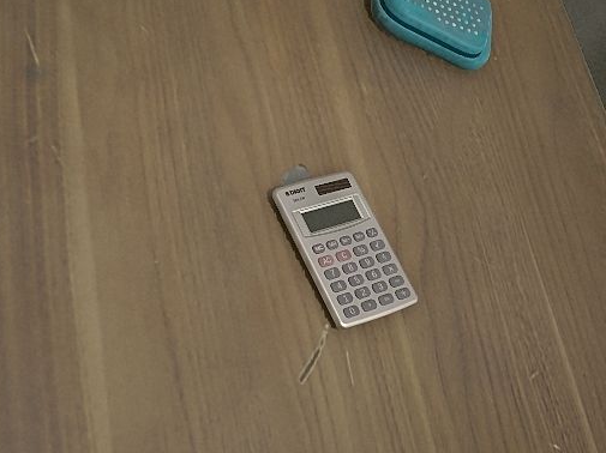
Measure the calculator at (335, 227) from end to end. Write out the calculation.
True size: about 8.8 cm
Opposite edges: (311, 178), (380, 318)
Size in pixels = sqrt((380 - 311)^2 + (318 - 178)^2) = 156 px
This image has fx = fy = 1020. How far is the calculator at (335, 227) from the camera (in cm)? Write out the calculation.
Depth = focal length * true size / size in pixels = 1020 * 8.8 / 156 = 57.5 cm
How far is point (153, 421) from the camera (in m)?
0.477
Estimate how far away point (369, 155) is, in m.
0.615
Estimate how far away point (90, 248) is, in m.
0.511
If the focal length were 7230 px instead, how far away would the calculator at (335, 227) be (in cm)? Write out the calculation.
Depth = focal length * true size / size in pixels = 7230 * 8.8 / 156 = 407.8 cm
